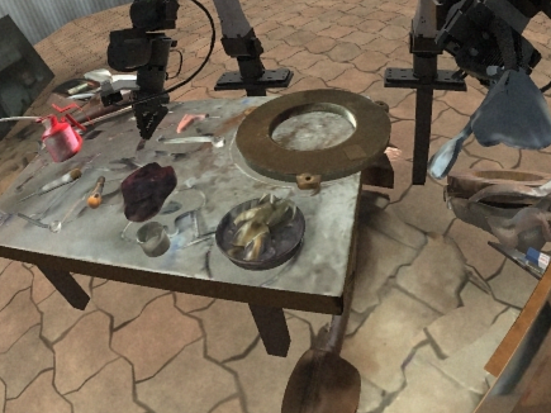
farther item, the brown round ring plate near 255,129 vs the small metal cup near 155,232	The brown round ring plate
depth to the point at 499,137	25 cm
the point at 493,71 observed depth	30 cm
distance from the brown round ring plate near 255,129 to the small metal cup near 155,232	31 cm
